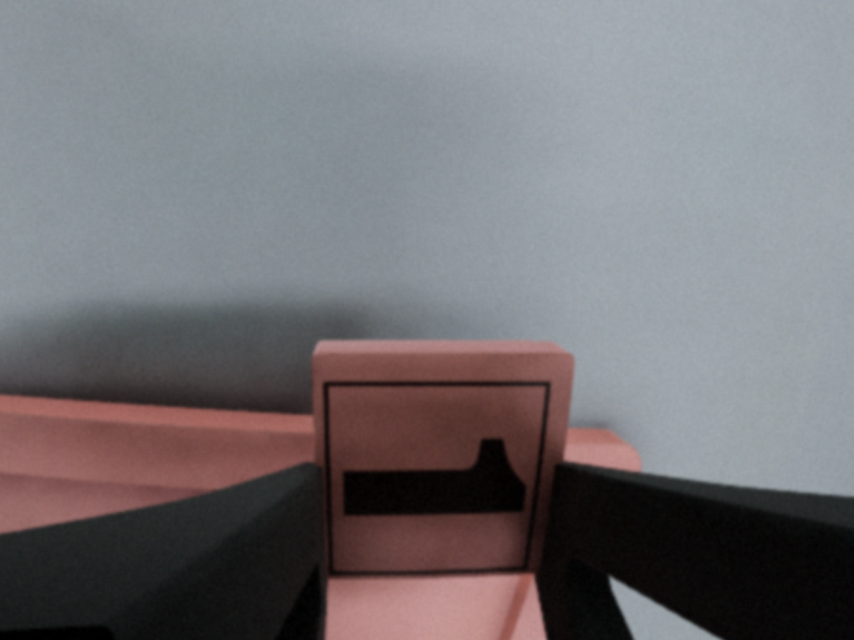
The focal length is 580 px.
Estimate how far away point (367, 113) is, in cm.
10.9
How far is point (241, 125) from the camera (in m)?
0.106
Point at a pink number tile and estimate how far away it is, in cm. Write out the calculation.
Location: (427, 438)
Opposite edges: (315, 459), (563, 459)
Size in the image = 563 - 315 = 248 px
True size ≈ 3.0 cm
Distance from the camera = focal length * true size / size in the image = 580 * 3.0 / 248 = 7.0 cm
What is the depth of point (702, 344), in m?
0.143
